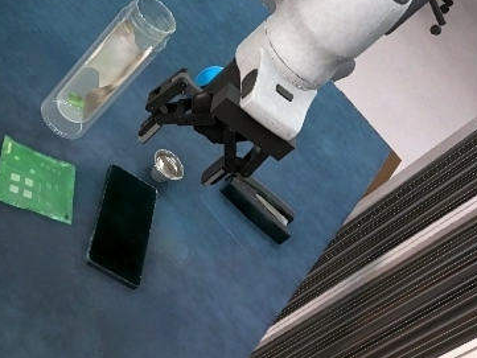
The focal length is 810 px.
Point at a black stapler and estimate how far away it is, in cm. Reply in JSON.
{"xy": [268, 204], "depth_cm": 114.3}
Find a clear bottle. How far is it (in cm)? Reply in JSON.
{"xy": [142, 33], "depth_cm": 86.8}
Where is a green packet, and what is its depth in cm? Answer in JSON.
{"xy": [33, 182], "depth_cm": 90.2}
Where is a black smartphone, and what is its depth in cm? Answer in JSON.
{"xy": [115, 231], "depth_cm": 93.6}
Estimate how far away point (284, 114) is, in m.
0.772
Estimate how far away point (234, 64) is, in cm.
83.8
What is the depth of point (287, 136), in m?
0.782
